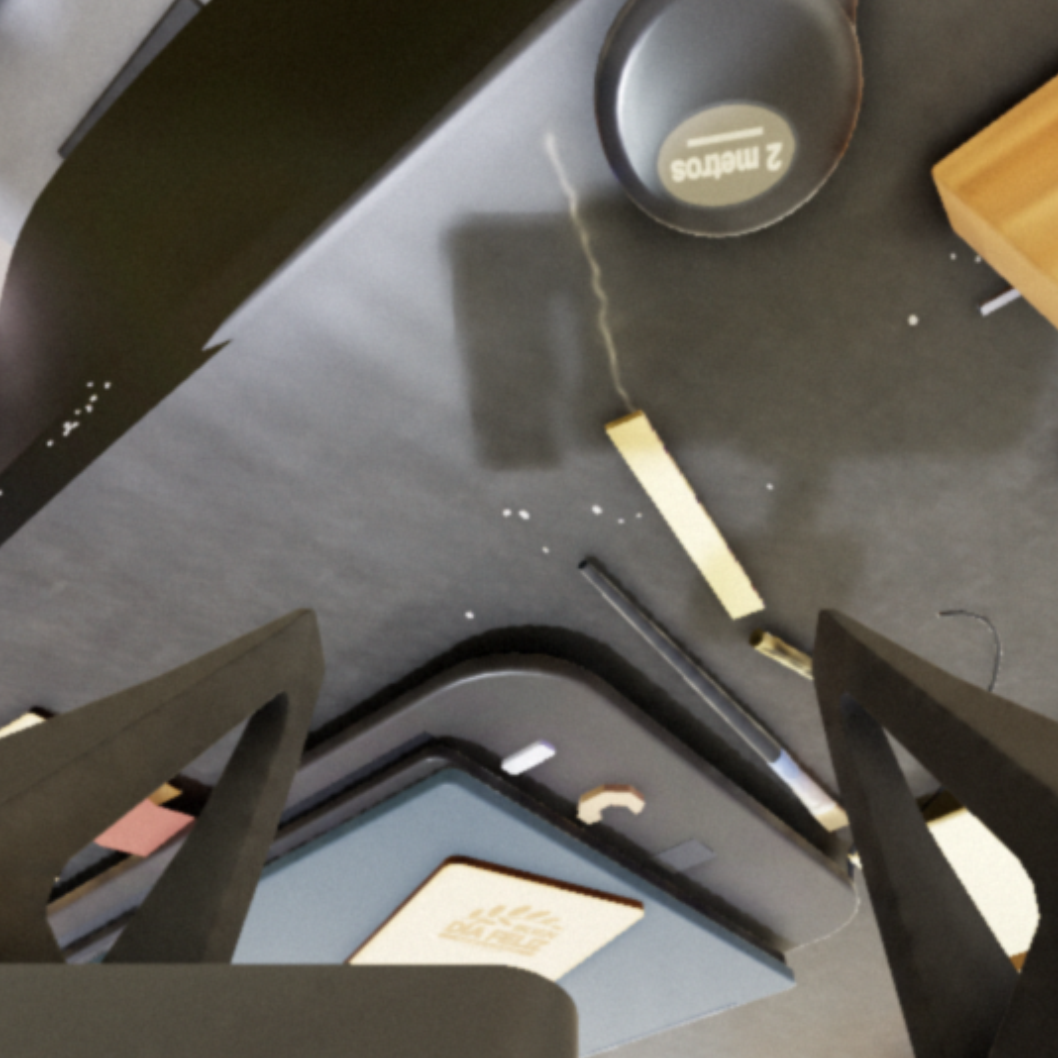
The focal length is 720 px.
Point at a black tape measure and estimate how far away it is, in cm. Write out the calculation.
Pixel: (755, 111)
Edge pixels: (596, 65), (861, 62)
Apparent span = √((861 − 596)² + (65 − 62)²) = 265 px
Real span ≈ 4.8 cm
Distance = focal length × real span ÷ apparent span = 720 × 4.8 ÷ 265 = 13.0 cm
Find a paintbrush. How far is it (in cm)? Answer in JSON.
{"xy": [815, 801], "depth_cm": 29.3}
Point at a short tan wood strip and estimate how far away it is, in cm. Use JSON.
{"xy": [688, 512], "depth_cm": 20.9}
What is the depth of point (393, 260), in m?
0.167
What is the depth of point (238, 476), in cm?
19.9
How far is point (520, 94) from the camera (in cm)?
14.9
